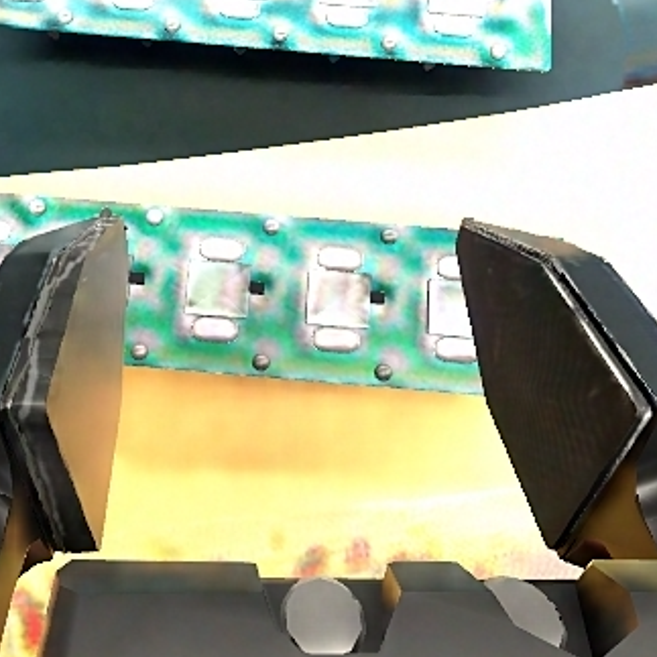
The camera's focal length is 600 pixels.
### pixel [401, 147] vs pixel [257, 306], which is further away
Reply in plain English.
Pixel [401, 147].

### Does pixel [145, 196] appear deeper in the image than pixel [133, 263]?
Yes

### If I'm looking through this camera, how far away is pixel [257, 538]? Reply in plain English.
Depth: 16 cm.

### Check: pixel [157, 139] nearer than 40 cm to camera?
Yes

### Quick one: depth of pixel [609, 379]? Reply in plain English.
The camera is 7 cm from pixel [609, 379].

